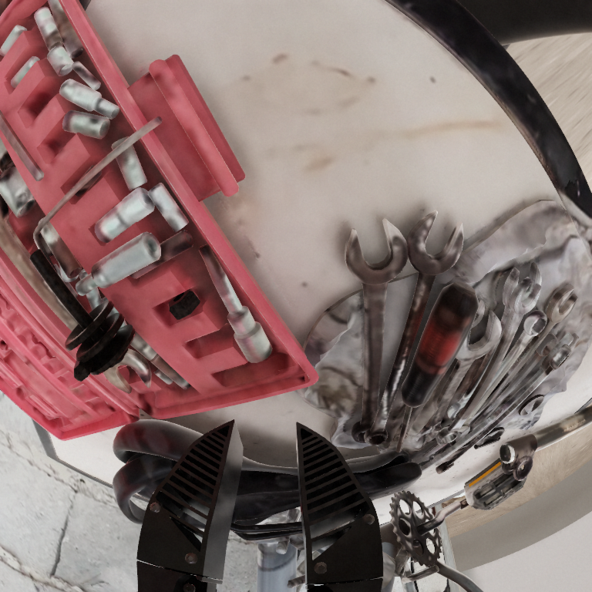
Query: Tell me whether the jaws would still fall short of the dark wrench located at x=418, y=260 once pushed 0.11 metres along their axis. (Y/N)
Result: N
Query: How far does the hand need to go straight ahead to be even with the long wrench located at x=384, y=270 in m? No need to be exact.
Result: 0.05 metres
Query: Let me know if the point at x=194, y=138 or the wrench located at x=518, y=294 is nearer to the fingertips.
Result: The point at x=194, y=138
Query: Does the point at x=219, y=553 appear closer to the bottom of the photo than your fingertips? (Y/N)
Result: Y
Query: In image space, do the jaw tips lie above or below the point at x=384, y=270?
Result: Below
